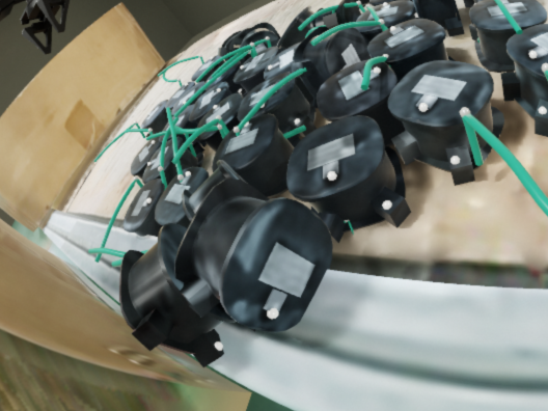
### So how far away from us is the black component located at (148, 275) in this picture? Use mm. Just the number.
82

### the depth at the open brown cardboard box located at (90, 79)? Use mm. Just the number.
434

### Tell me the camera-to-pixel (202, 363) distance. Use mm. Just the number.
89

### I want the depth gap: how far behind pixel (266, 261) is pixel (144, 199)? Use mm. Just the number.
95

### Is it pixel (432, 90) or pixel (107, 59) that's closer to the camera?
pixel (432, 90)

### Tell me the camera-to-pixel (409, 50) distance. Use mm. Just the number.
104

